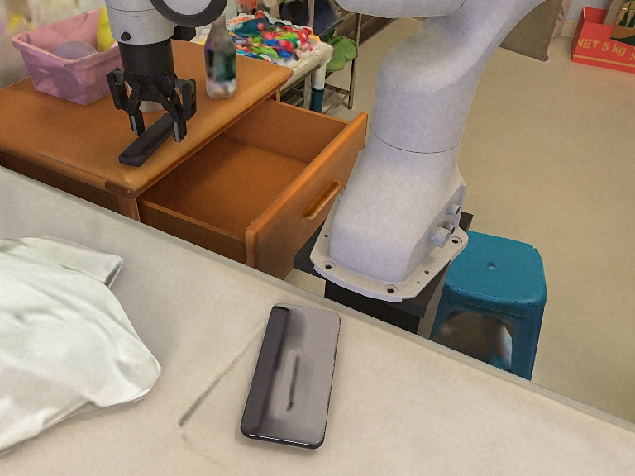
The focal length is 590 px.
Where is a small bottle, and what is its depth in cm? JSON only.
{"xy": [217, 43], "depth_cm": 103.3}
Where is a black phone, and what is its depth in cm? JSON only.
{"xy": [289, 396], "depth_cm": 55.7}
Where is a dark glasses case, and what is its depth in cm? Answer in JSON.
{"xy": [140, 154], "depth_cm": 89.9}
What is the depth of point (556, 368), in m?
1.272
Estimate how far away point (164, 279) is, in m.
0.692
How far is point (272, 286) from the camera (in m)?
0.701
